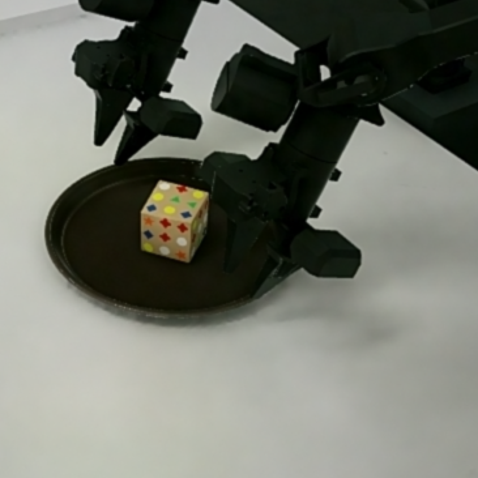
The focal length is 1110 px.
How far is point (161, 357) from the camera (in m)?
1.077
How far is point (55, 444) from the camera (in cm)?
99.2
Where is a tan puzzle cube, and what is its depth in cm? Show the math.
Location: (162, 222)
Edge pixels: (164, 255), (183, 185)
Span in pixels = sqrt((183 - 164)**2 + (255 - 185)**2) = 73 px
Physical span ~ 7.7 cm
Depth = focal length * physical span / span in pixels = 1110 * 7.7 / 73 = 117.1 cm
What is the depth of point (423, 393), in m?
1.040
